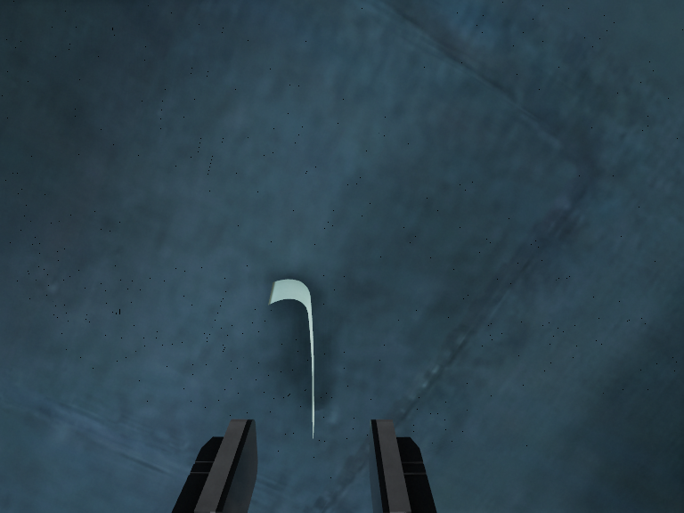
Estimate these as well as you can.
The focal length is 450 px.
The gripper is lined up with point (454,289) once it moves 57 mm right and 30 mm up.
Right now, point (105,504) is 146 mm from the gripper tips.
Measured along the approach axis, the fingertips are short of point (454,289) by 63 mm.
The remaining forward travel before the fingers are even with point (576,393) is 64 mm.
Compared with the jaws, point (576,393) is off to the right.
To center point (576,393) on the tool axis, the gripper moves 116 mm right and 20 mm down.
